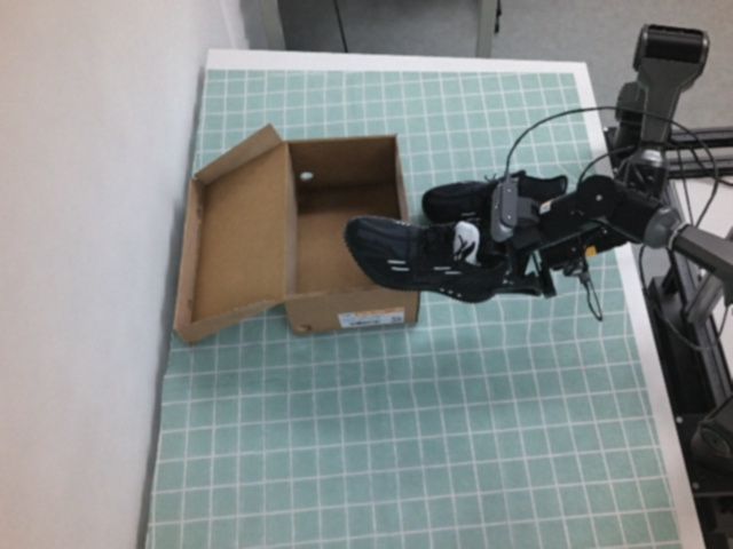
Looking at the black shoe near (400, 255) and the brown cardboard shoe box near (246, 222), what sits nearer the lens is the black shoe.
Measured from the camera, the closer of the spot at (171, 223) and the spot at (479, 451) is the spot at (479, 451).
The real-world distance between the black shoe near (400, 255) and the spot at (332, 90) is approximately 0.62 m.
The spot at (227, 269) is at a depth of 1.39 m.
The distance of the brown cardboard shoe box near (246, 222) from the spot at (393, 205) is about 0.28 m.
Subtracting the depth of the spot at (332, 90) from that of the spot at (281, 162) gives -0.26 m.
